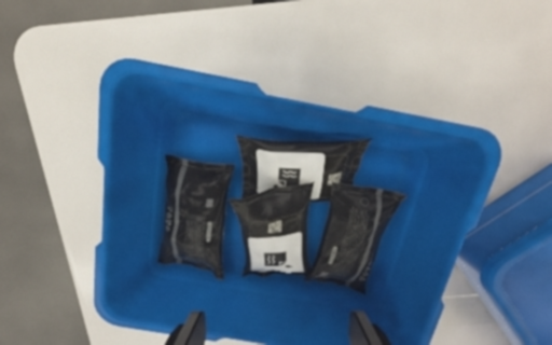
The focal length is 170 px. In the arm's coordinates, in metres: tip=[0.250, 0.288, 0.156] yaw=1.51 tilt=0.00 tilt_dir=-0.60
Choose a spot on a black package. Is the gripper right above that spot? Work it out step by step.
Black package: pixel (268, 244)
Spot straight below the gripper: (276, 243)
Gap right in the picture ≈ -0.009 m
Gap up in the picture ≈ -0.001 m
Picture right, in the arm's axes = (cos(yaw), sin(yaw)) = (cos(1.51), sin(1.51)) = (0.061, 0.998)
Picture up, in the arm's axes = (-sin(yaw), cos(yaw)) = (-0.998, 0.061)
Move = gap right · picture right + gap up · picture up = -0.009 · (0.061, 0.998) + (-0.001) · (-0.998, 0.061) = (0.000, -0.009) m
Goal = tip + move = (0.250, 0.288) + (0.000, -0.009) = (0.250, 0.279) m
Distance to move = √(0.000² + (-0.009)²) = 0.009 m
Lined up (within 0.02 m)? 0.009 < 0.02, so yes
